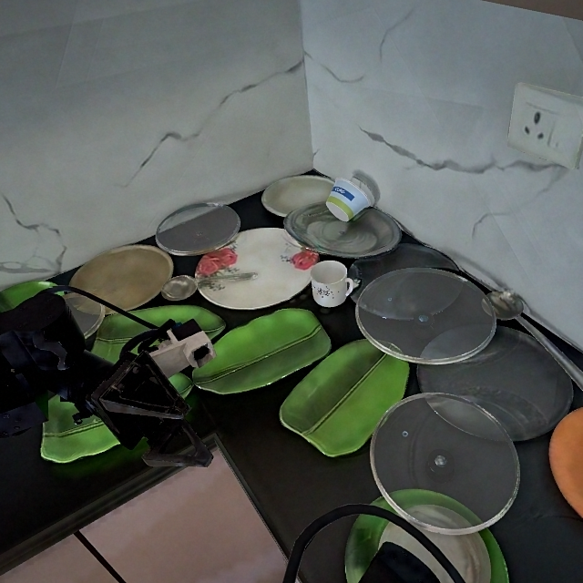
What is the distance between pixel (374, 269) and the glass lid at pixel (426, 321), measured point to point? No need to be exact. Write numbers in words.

twenty centimetres

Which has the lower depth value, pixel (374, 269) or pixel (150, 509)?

pixel (150, 509)

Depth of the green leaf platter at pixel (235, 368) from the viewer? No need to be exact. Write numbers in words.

eighty-nine centimetres

